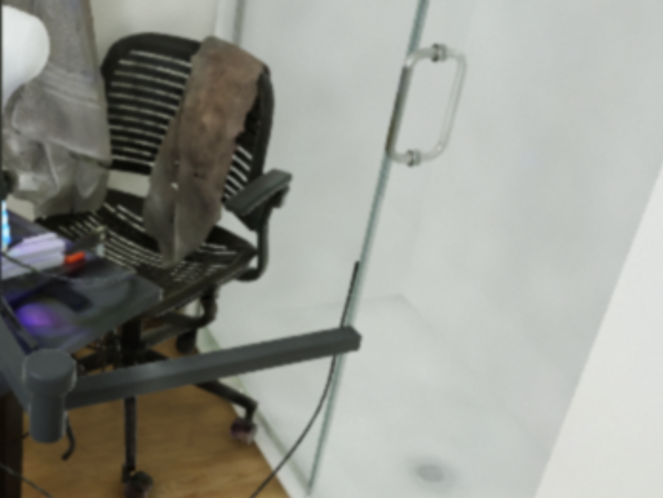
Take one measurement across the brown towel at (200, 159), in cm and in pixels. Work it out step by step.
Actual size: about 52.8 cm
Edges: (163, 268), (240, 47)
Size in pixels = sqrt((240 - 163)^2 + (268 - 47)^2) = 234 px
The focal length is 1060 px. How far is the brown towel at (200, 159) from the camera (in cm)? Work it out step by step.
Depth = focal length * actual size / size in pixels = 1060 * 52.8 / 234 = 239.2 cm
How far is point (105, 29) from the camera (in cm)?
247.8
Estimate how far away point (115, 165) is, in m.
2.57
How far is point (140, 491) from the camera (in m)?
2.41
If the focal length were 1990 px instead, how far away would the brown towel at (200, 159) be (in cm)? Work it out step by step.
Depth = focal length * actual size / size in pixels = 1990 * 52.8 / 234 = 449.0 cm
